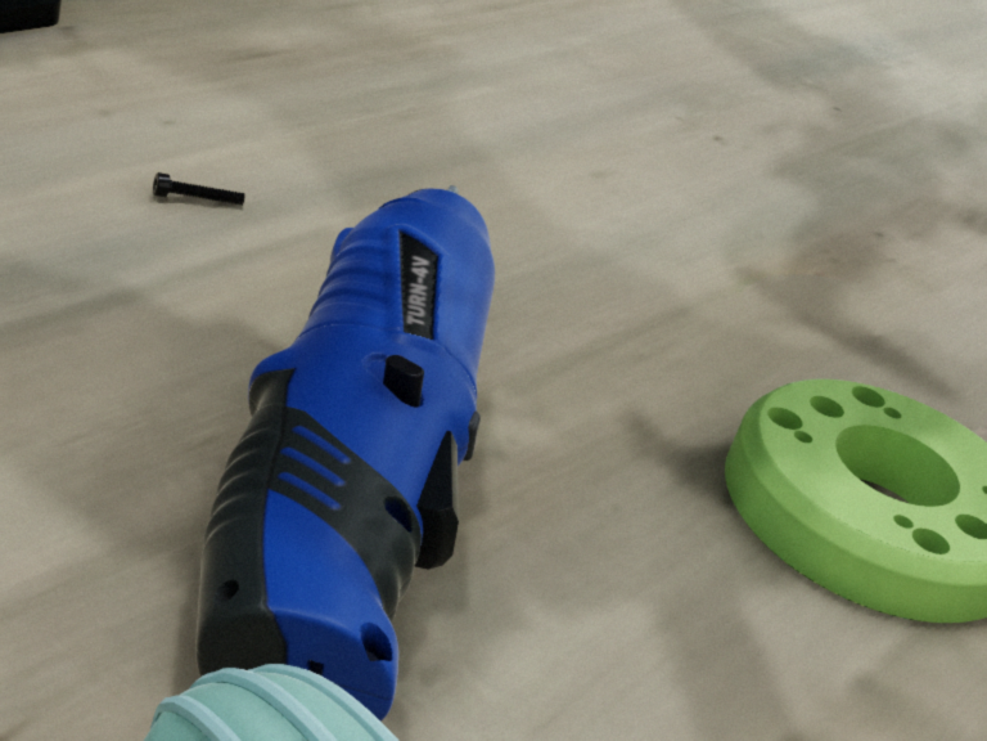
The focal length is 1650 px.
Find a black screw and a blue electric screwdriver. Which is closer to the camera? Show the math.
Black screw: pixel (162, 182), depth ≈ 52.0 cm
Blue electric screwdriver: pixel (309, 495), depth ≈ 36.1 cm
Comparison: 36.1 < 52.0
Answer: blue electric screwdriver
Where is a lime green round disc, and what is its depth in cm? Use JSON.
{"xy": [834, 422], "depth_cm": 48.3}
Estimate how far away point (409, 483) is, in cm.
37.8
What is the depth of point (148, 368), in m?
0.448
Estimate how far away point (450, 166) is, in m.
0.602
